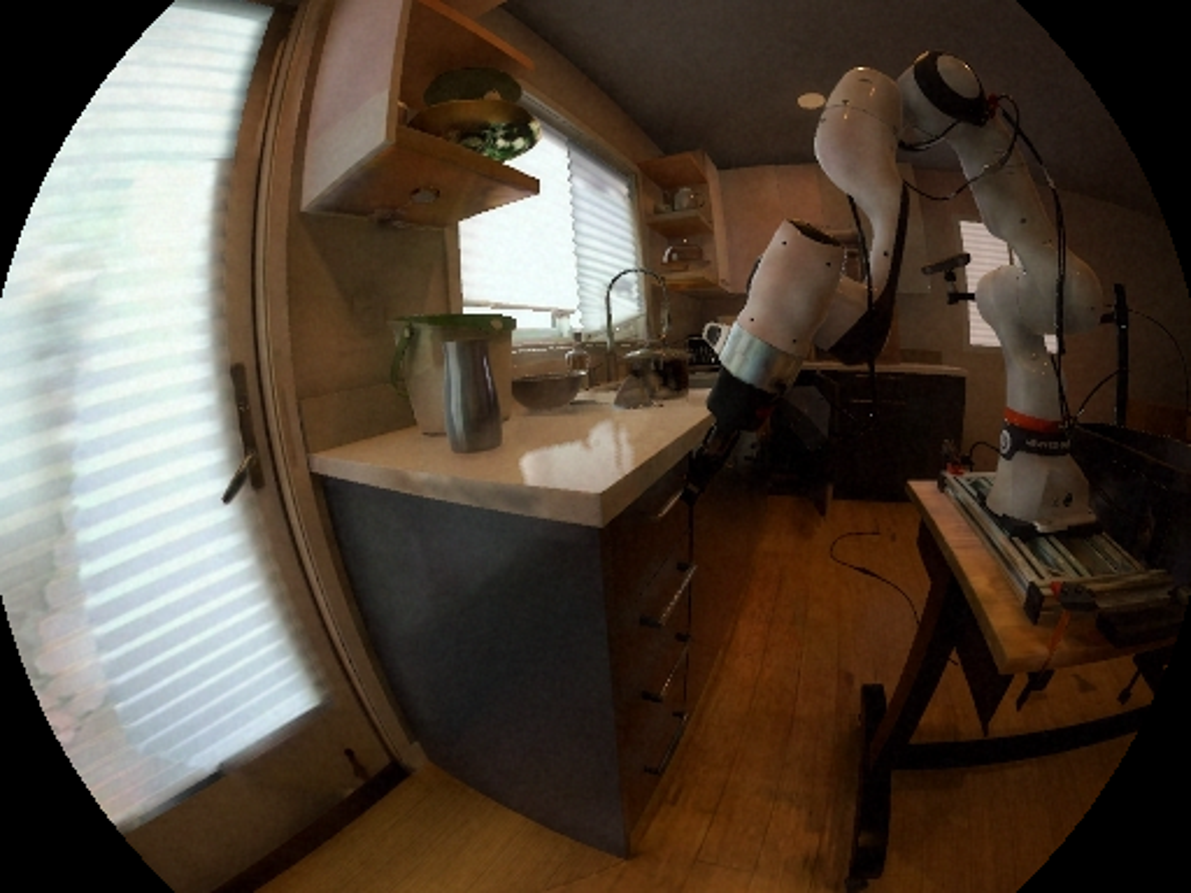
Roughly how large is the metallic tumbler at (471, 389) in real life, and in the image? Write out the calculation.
Physical span ≈ 15.9 cm
Edge pixels: (468, 339), (475, 453)
Span in the image = √((475 − 468)² + (453 − 339)²) = 114 px
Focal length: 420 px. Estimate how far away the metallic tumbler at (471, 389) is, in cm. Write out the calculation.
Depth = focal length × physical span ÷ span in the image = 420 × 15.9 ÷ 114 = 58.6 cm
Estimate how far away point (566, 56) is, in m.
1.320
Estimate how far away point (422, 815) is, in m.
0.720
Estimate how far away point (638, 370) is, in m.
0.983
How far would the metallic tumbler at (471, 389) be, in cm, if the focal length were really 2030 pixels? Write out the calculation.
Depth = focal length × physical span ÷ span in the image = 2030 × 15.9 ÷ 114 = 283.1 cm
